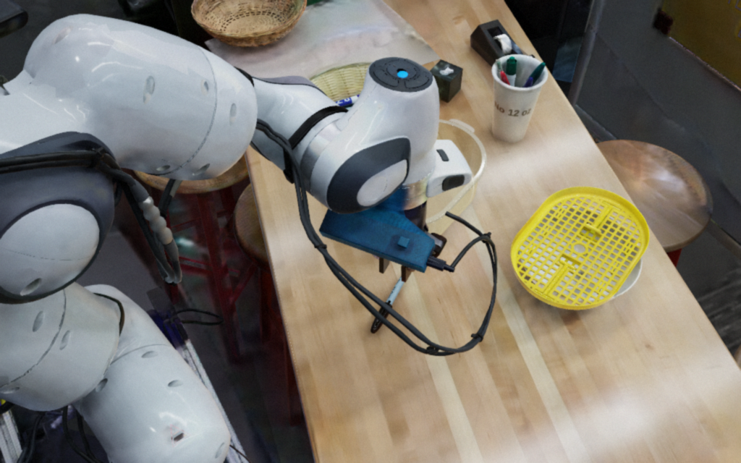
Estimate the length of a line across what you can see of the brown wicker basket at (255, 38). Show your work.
Actual span: about 18.7 cm
Opposite edges: (197, 23), (296, 23)
Apparent span = 296 - 197 = 99 px
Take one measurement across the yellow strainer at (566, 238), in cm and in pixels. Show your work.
Actual span: about 15.8 cm
Opposite edges: (532, 215), (625, 279)
Apparent span = sqrt((625 - 532)^2 + (279 - 215)^2) = 113 px
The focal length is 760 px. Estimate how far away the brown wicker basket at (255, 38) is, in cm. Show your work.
Depth = focal length * actual span / apparent span = 760 * 18.7 / 99 = 143.6 cm
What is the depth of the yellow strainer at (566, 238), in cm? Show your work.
Depth = focal length * actual span / apparent span = 760 * 15.8 / 113 = 106.3 cm
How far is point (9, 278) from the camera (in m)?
0.454
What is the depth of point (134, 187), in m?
0.512
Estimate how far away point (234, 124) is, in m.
0.598
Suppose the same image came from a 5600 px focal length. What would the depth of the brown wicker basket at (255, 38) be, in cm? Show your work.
Depth = focal length * actual span / apparent span = 5600 * 18.7 / 99 = 1057.8 cm
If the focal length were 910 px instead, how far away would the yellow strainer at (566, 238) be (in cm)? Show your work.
Depth = focal length * actual span / apparent span = 910 * 15.8 / 113 = 127.2 cm
